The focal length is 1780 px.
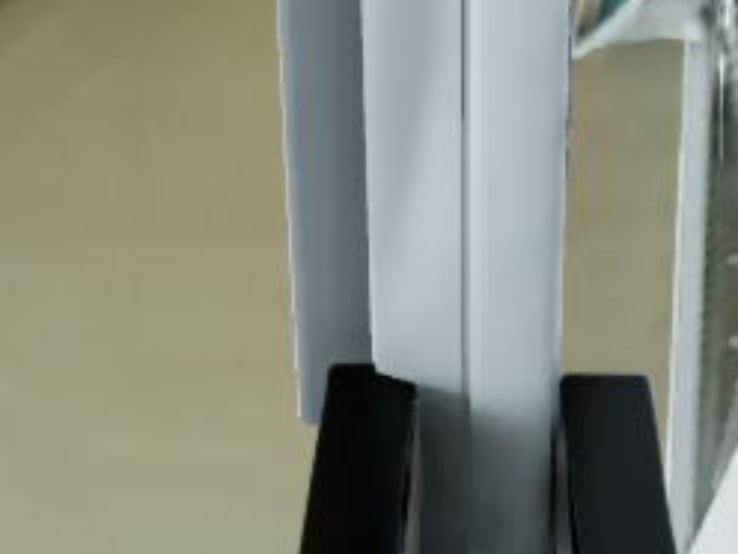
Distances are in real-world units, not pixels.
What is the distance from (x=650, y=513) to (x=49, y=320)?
1.232m

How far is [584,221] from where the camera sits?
4.240 feet

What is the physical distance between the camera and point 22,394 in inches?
51.85

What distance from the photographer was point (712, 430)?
1131mm

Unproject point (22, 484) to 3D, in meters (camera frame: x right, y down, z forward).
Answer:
(-0.251, 0.150, 1.300)

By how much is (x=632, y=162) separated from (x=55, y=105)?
1.432 feet

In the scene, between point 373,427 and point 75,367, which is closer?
point 373,427

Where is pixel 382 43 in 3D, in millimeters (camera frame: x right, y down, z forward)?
(1, -16, 125)

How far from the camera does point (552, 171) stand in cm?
12.3

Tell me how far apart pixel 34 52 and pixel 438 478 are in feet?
4.216

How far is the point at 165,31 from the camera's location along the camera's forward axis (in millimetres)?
1373

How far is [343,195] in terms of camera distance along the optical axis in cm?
14.5

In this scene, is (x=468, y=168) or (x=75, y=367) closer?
(x=468, y=168)

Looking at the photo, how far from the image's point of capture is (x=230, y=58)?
4.463ft

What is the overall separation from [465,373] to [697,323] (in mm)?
1052

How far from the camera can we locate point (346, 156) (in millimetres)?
144
